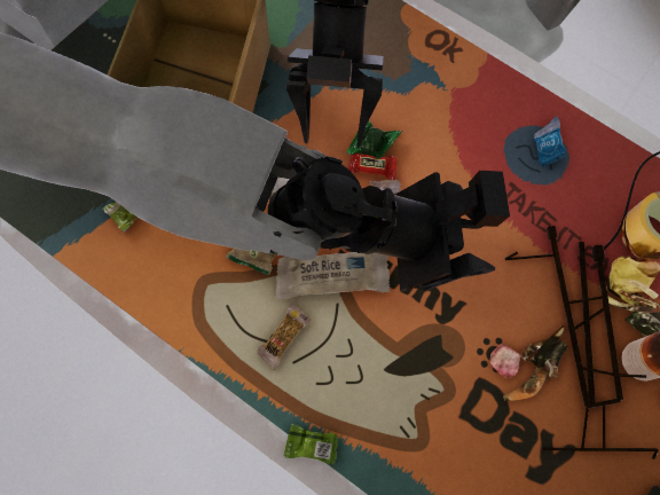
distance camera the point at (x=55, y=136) 45.9 cm
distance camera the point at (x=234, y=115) 48.7 cm
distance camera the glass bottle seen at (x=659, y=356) 62.8 cm
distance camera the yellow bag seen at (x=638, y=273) 70.3 cm
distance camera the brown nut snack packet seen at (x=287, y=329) 69.2 cm
